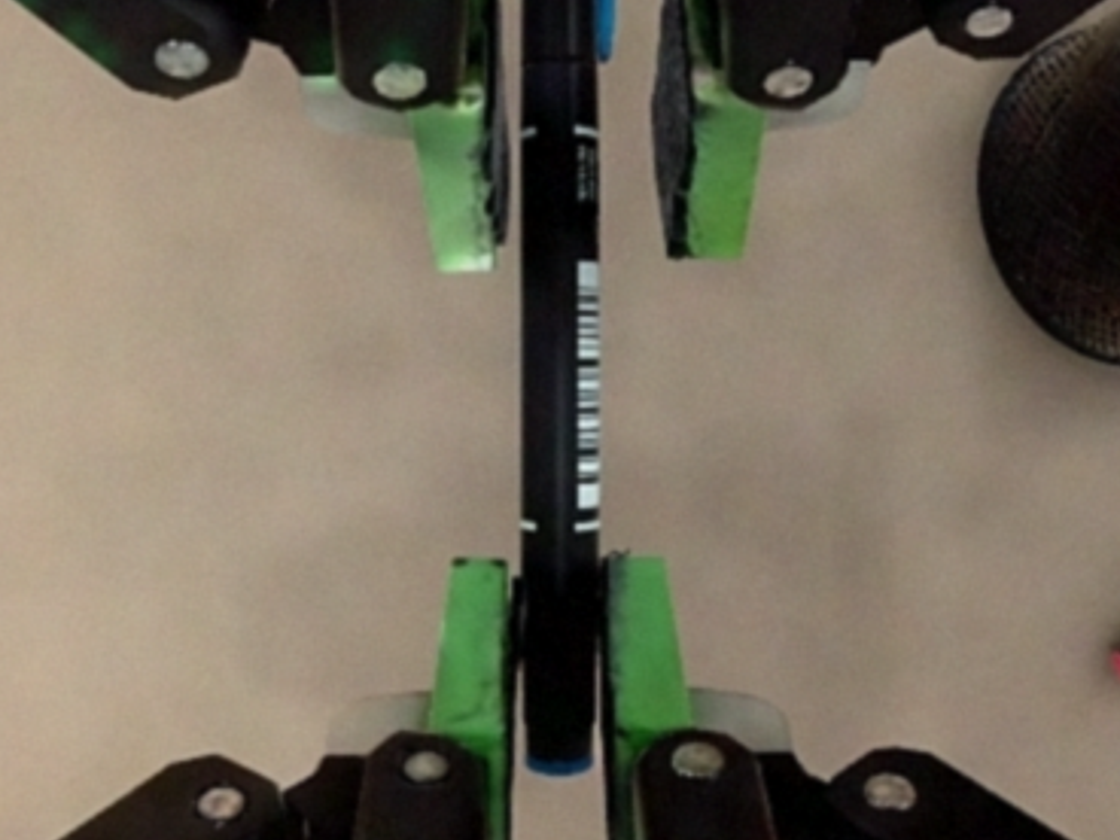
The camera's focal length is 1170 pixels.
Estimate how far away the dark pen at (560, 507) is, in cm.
15.3
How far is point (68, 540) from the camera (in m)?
0.251
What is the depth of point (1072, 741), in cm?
24.7
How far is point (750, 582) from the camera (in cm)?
25.0
